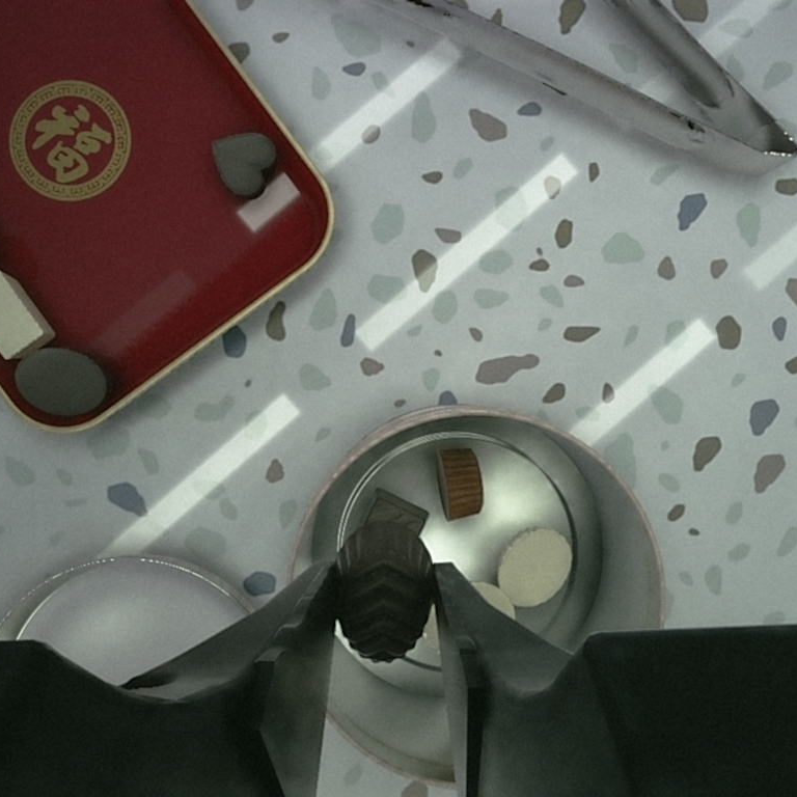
- fingertip-to-white oval chocolate at pixel column 547, row 565 lateral offset: right by 6.9 centimeters
- fingertip advance needed to reach the brown chocolate at pixel column 452, row 471: 7.6 centimeters
- distance camera to the white oval chocolate at pixel column 547, row 565: 23.2 centimeters
- TCP lateral offset to the dark chocolate at pixel column 57, row 394: left by 14.3 centimeters
- lateral correction for the brown chocolate at pixel column 452, row 471: right by 2.9 centimeters
- axial distance tip to the dark chocolate at pixel column 57, row 394: 10.7 centimeters
